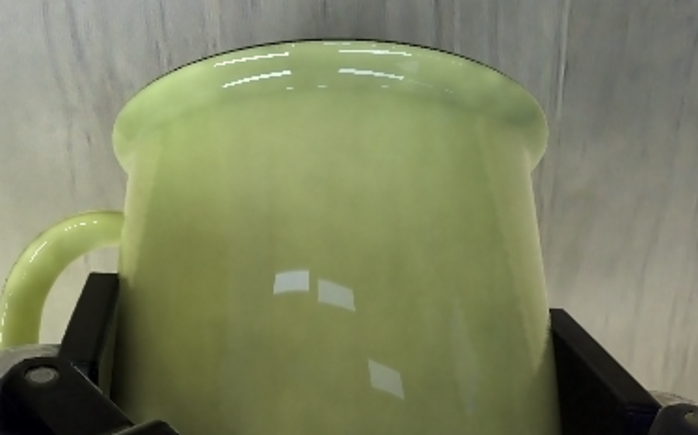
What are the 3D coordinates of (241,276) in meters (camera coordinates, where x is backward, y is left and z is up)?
(-0.121, 0.018, -0.009)

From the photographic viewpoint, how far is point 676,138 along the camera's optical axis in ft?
0.793

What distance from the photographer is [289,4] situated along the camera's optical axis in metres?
0.226

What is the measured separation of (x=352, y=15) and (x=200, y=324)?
13.5 cm

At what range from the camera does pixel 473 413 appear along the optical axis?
4.72 inches

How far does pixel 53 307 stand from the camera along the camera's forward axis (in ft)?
0.921

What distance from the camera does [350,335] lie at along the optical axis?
0.382 ft

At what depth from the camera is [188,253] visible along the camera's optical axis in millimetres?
126

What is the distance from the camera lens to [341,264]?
0.120 meters

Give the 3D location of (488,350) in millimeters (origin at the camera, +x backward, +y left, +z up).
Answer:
(-125, -21, -20)

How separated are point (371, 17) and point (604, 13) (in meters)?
0.064

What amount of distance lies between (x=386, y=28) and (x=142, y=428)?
0.540 ft

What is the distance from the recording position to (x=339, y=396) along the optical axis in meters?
0.113

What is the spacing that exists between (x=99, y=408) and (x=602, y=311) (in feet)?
0.672

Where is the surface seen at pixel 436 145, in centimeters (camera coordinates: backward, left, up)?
(-13.3, -1.4, 1.3)

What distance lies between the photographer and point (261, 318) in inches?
4.63
